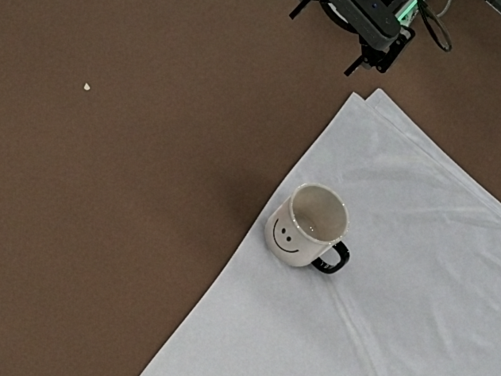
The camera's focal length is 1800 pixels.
Query: Please work out how wide the white mug at pixel (292, 233) is. A rough figure will do.
Result: In reality, the white mug at pixel (292, 233) is 0.1 m wide.
